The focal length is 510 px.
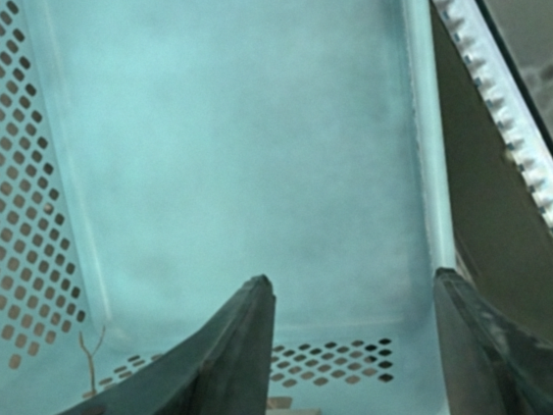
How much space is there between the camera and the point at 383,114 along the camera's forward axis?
0.831ft

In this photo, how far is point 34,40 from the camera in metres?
0.30

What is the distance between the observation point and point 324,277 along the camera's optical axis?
0.894 feet

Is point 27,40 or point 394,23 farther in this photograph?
point 27,40

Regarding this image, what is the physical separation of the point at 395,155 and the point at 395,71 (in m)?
0.04

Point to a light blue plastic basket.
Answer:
(212, 209)

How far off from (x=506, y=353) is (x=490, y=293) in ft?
0.59

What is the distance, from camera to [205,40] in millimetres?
277

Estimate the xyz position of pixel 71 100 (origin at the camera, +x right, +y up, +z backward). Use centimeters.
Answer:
(-11.0, 5.8, -30.5)

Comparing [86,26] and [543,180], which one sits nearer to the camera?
[543,180]

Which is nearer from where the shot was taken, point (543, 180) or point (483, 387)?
point (483, 387)

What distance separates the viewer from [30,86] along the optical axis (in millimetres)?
314

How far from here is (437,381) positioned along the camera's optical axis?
0.19 meters

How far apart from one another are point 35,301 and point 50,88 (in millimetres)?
126

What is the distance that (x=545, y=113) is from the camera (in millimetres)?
234

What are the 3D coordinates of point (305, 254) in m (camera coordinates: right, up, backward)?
(0.017, -0.026, -0.274)

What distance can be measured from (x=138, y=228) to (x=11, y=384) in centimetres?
9.7

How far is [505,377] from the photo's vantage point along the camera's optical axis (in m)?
0.08
